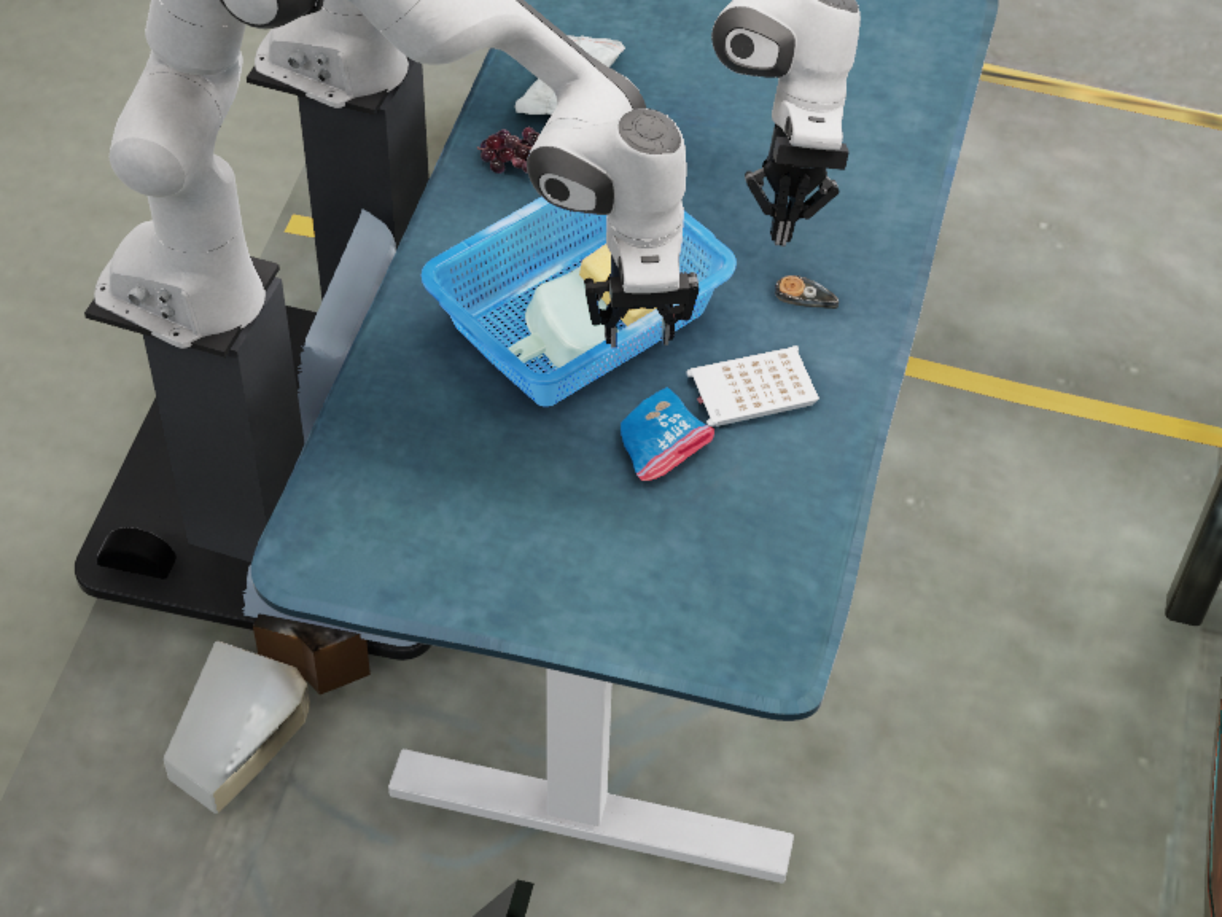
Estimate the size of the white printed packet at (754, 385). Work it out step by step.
True span ~ 14.9 cm
Endpoints: (697, 399), (807, 374)
Apparent span = sqrt((807 - 697)**2 + (399 - 374)**2) = 113 px
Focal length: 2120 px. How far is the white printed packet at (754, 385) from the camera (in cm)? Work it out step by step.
Distance from the camera = focal length * true span / apparent span = 2120 * 14.9 / 113 = 279.5 cm
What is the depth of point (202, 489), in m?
3.045
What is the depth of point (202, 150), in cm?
251.7
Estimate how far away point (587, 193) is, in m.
2.361
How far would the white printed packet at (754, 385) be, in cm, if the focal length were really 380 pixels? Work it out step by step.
Distance from the camera = focal length * true span / apparent span = 380 * 14.9 / 113 = 50.1 cm
